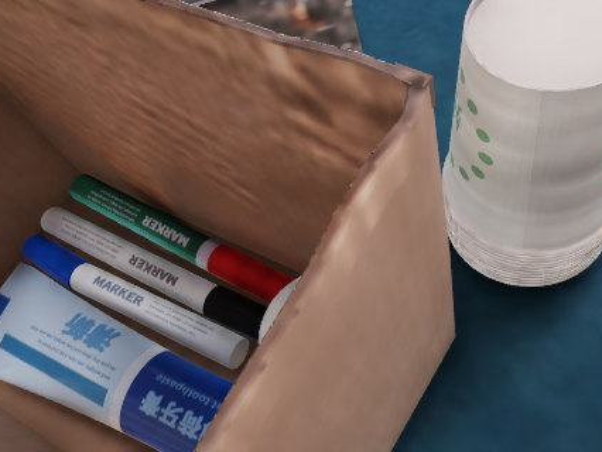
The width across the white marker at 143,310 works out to 1.4 centimeters.
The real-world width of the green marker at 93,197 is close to 1.5 centimeters.
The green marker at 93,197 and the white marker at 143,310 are 7.6 centimeters apart.
